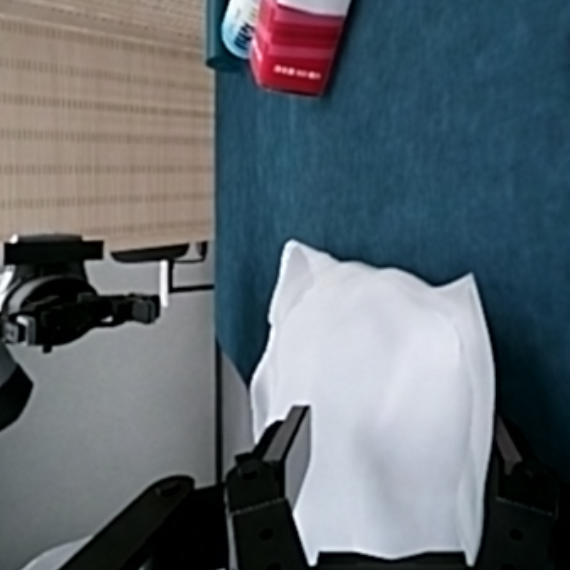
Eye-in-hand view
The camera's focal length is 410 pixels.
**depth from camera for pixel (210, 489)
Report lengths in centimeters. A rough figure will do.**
That's 13 cm.

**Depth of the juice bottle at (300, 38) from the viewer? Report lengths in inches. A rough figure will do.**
Around 11 in.

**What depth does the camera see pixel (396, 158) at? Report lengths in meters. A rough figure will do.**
It's 0.23 m away.

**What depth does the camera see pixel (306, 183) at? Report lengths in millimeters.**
About 395 mm from the camera.

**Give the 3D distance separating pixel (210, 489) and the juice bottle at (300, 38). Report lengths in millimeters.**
About 290 mm apart.

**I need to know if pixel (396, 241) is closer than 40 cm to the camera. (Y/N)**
Y

